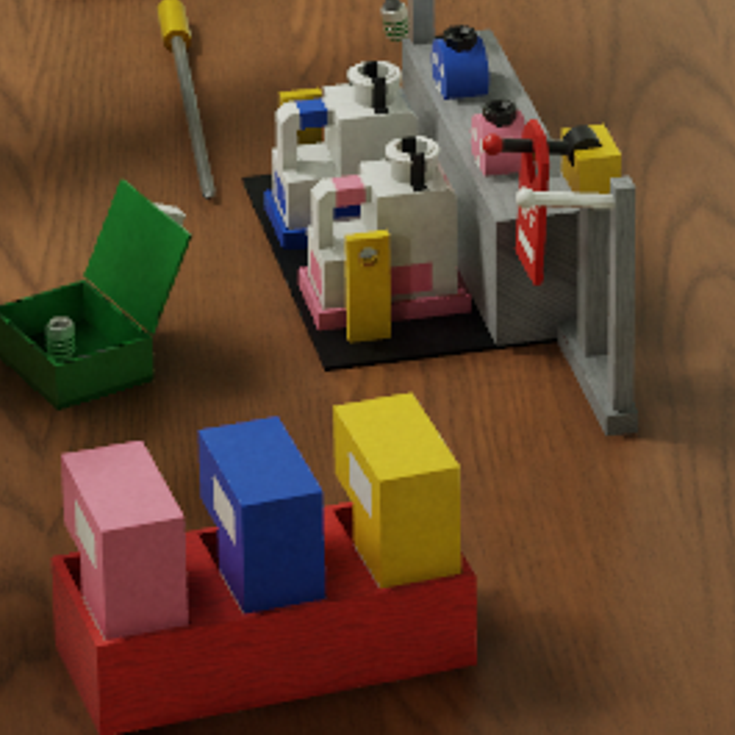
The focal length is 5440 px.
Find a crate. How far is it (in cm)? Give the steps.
Pixel: (226, 650)
Endpoints: (58, 649), (474, 573)
Apparent size = sqrt((474 - 58)**2 + (649 - 573)**2) = 423 px
Real size ~ 23.3 cm
Distance = focal length * real size / apparent size = 5440 * 23.3 / 423 = 299.7 cm
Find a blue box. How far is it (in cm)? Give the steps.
Pixel: (256, 545)
Endpoints: (249, 422), (281, 607)
Apparent size = sqrt((281 - 249)**2 + (607 - 422)**2) = 188 px
Real size ~ 10.7 cm
Distance = focal length * real size / apparent size = 5440 * 10.7 / 188 = 309.6 cm
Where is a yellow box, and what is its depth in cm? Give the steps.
Pixel: (386, 450)
Endpoints: (384, 396), (417, 582)
Apparent size = sqrt((417 - 384)**2 + (582 - 396)**2) = 189 px
Real size ~ 10.8 cm
Distance = focal length * real size / apparent size = 5440 * 10.8 / 189 = 310.9 cm
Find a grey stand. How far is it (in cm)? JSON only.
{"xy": [586, 187], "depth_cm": 322.1}
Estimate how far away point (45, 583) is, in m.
3.094
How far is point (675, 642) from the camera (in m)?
3.043
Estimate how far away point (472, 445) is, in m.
3.228
